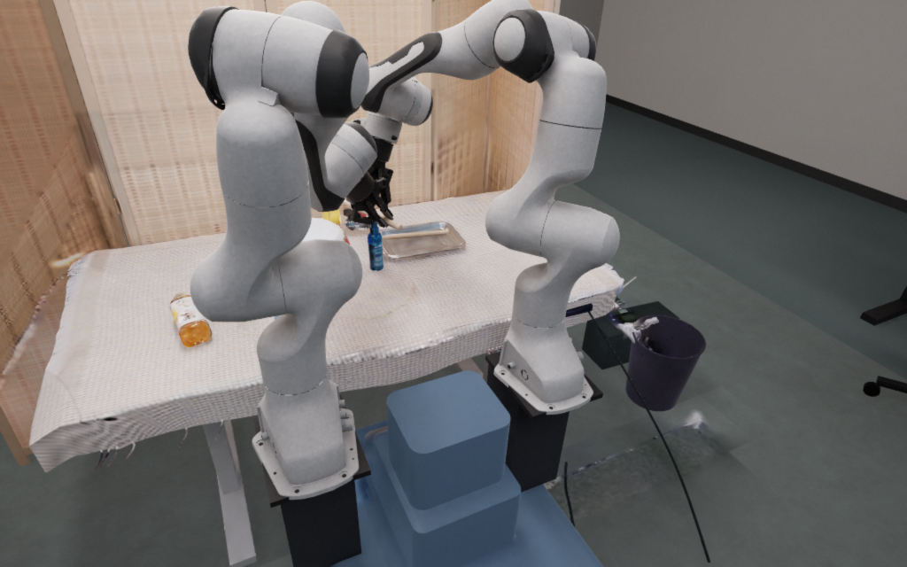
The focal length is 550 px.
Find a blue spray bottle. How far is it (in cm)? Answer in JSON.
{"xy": [374, 263], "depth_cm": 153.6}
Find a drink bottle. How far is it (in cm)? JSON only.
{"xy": [197, 327], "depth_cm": 123.0}
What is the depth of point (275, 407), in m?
0.934
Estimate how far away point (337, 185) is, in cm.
102.7
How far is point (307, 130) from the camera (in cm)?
86.2
